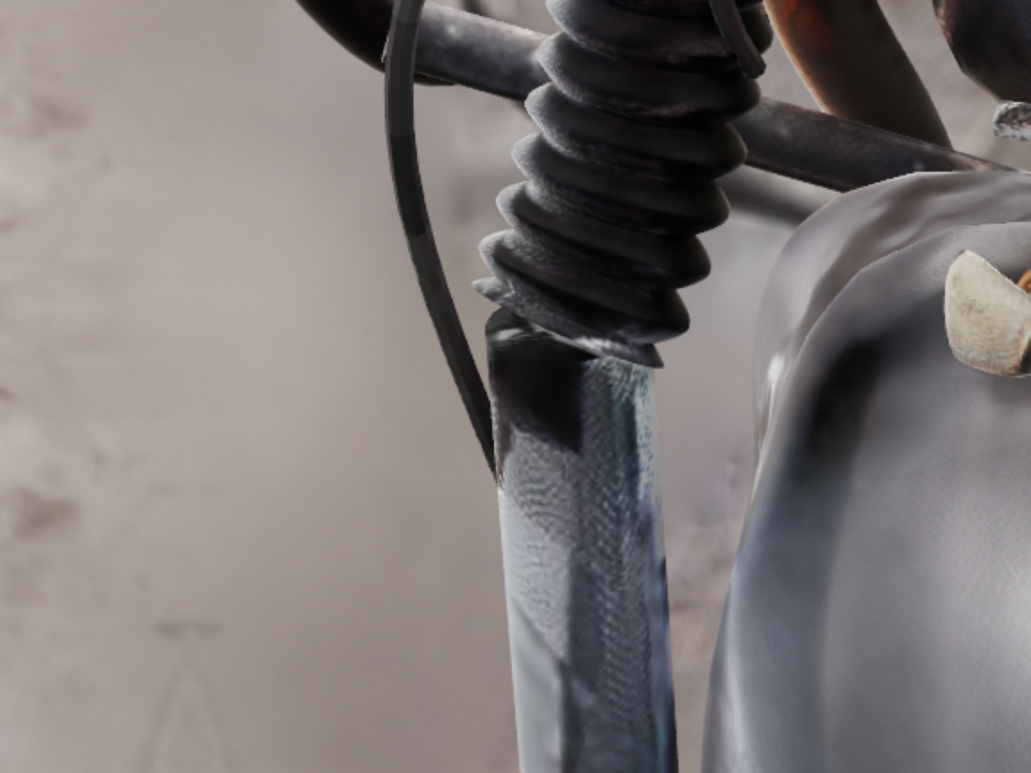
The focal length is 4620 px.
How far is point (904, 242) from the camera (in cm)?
122.0
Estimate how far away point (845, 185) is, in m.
1.625
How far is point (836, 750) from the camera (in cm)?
101.1
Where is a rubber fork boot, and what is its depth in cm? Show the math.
Location: (596, 217)
Endpoints: (524, 105), (744, 161)
Size in the image = √((744 − 524)² + (161 − 105)²) = 227 px
Actual size ≈ 5.6 cm
Depth = focal length × actual size / size in the image = 4620 × 5.6 / 227 = 114.0 cm
